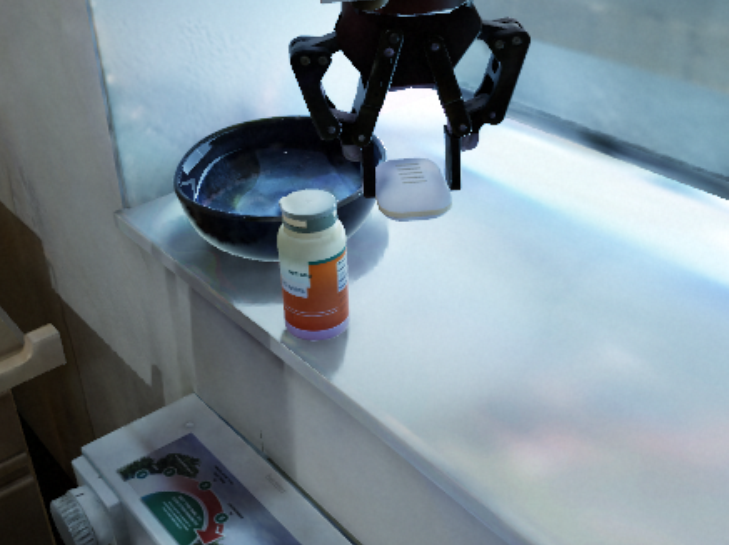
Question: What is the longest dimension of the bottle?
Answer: Around 11.1 cm long.

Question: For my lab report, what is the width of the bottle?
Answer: That'd be about 4.8 cm.

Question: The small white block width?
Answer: Approximately 4.6 cm.

